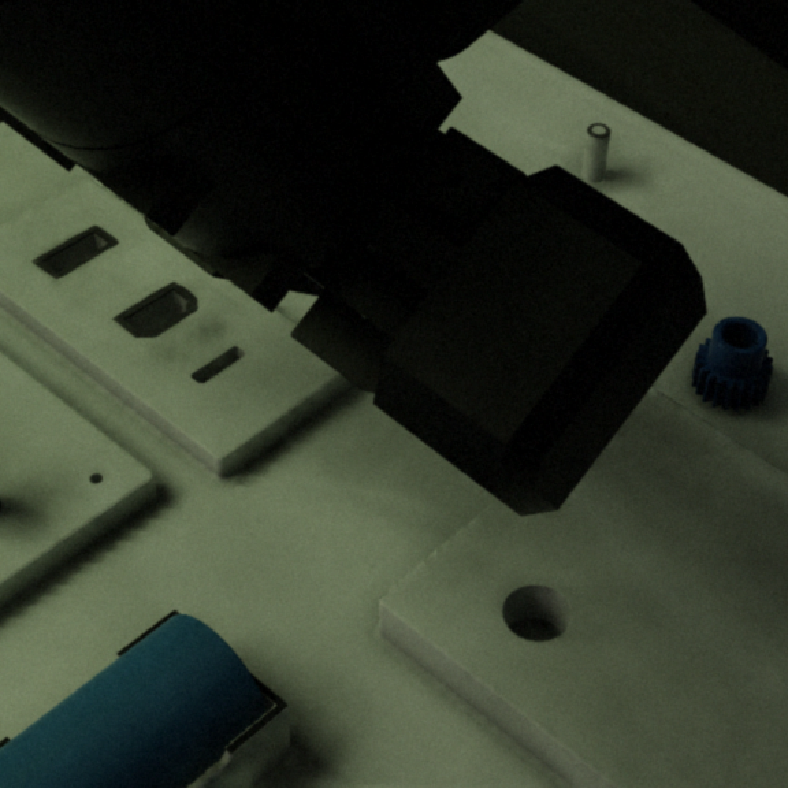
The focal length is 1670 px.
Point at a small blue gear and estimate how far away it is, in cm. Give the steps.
Location: (721, 368)
Edges: (732, 317), (732, 409)
Size in pixels = 409 - 317 = 92 px
Actual size ≈ 2.6 cm
Depth = focal length · actual size / size in pixels = 1670 · 2.6 / 92 = 47.2 cm
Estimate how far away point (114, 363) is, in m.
0.465
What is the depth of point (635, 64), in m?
0.607
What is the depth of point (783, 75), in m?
0.609
